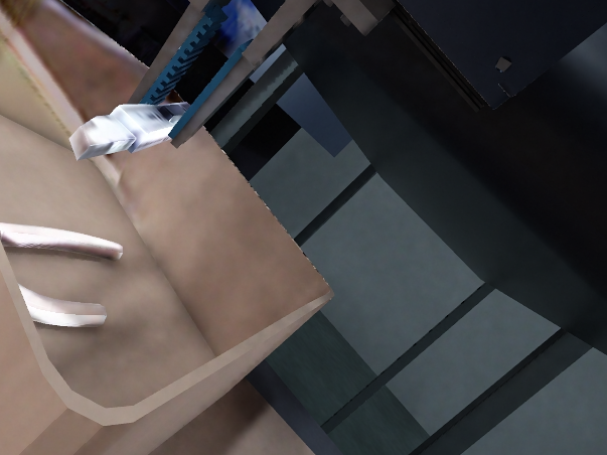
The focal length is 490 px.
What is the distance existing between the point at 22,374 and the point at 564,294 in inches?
13.25

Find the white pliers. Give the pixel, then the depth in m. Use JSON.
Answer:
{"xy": [24, 233], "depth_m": 0.250}

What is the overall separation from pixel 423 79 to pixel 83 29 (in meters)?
0.237

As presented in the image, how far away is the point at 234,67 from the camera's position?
0.584 ft

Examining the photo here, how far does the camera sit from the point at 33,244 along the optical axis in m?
0.257

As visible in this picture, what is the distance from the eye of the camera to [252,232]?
336 mm

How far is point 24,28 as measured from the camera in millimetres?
319

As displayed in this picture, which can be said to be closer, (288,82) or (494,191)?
(494,191)

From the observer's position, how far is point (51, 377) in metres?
0.085

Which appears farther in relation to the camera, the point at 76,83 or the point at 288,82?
the point at 288,82

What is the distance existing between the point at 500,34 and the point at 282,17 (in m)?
0.068

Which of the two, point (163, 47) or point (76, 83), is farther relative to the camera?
point (76, 83)

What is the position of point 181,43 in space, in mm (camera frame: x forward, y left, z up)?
(178, 44, 66)

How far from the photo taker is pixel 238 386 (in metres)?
0.334

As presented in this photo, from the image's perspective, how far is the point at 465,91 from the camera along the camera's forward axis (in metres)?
0.161

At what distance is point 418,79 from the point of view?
0.803 feet

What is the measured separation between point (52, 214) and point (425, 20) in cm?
25.3

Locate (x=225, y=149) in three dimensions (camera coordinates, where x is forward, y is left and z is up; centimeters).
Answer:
(67.9, 10.7, 10.8)
